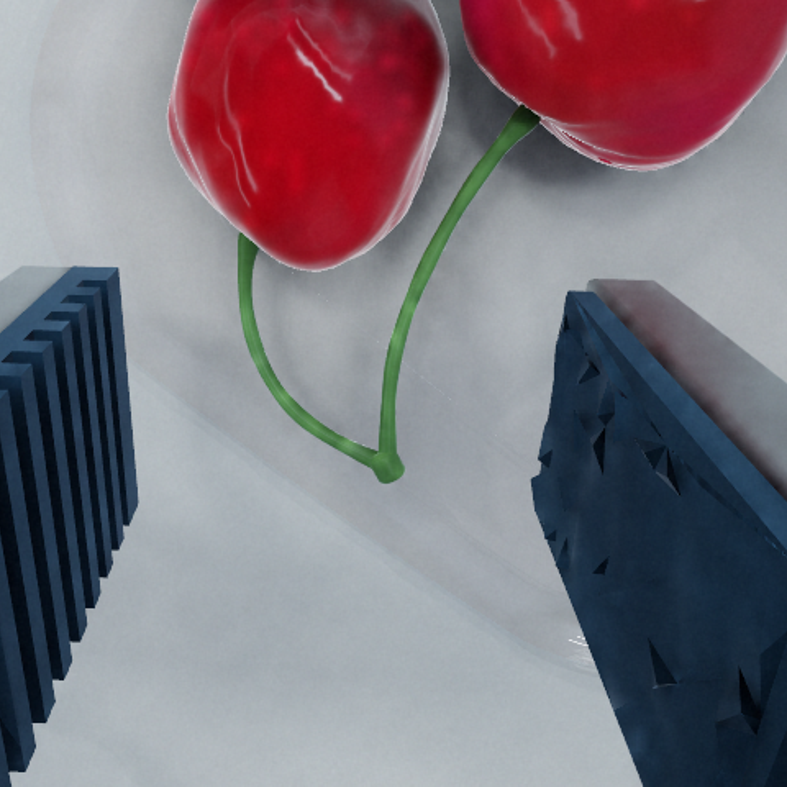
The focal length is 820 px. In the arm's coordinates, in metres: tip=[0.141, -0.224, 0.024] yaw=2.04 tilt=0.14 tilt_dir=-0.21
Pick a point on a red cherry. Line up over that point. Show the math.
Red cherry: pixel (281, 109)
Going straight down, the gripper lands at: (361, 248)
Gap right in the picture ~ -0.007 m
Gap up in the picture ~ 0.023 m
Picture right, in the arm's axes = (cos(yaw), sin(yaw)) = (cos(2.04), sin(2.04)) = (-0.452, 0.892)
Picture up, in the arm's axes = (-sin(yaw), cos(yaw)) = (-0.892, -0.452)
Move = gap right * picture right + gap up * picture up = -0.007 * (-0.452, 0.892) + 0.023 * (-0.892, -0.452) = (-0.017, -0.017) m
New position = tip + move = (0.141, -0.224) + (-0.017, -0.017) = (0.124, -0.241) m
Length of the move = sqrt((-0.017)**2 + (-0.017)**2) = 0.024 m
Lined up before moving (within 0.02 m)? 0.024 >= 0.02, so no
